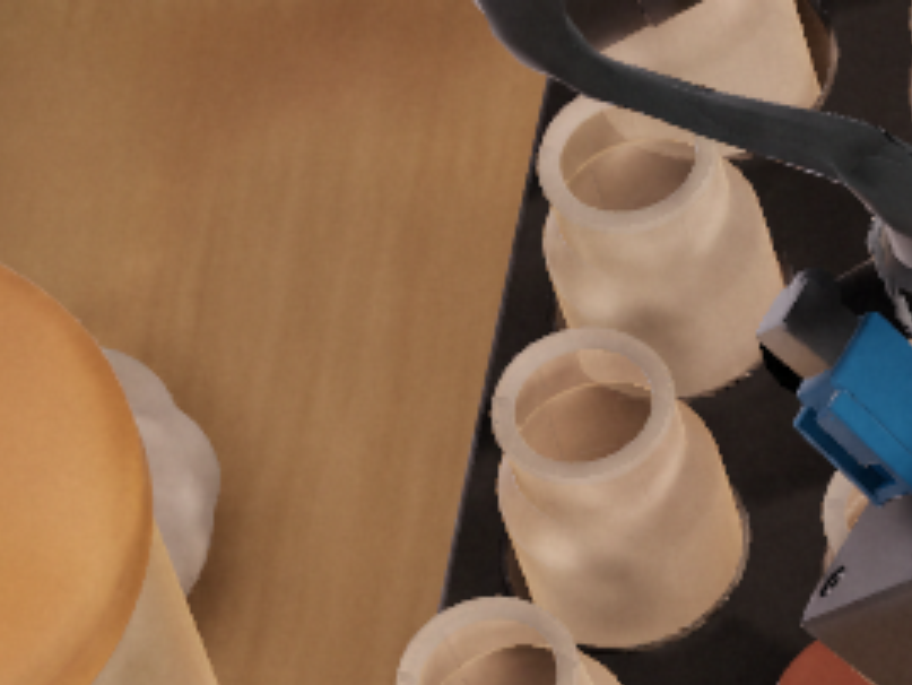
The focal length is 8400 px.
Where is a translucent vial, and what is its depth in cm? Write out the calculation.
Position in the image: (567, 408)
Opposite edges: (560, 332), (661, 636)
Size in pixels = sqrt((661 - 560)**2 + (636 - 332)**2) = 320 px
Physical size ~ 4.3 cm
Distance from the camera = focal length * physical size / size in pixels = 8400 * 4.3 / 320 = 112.9 cm
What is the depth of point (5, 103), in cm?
125.6
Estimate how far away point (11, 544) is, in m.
1.060
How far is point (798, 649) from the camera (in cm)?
109.3
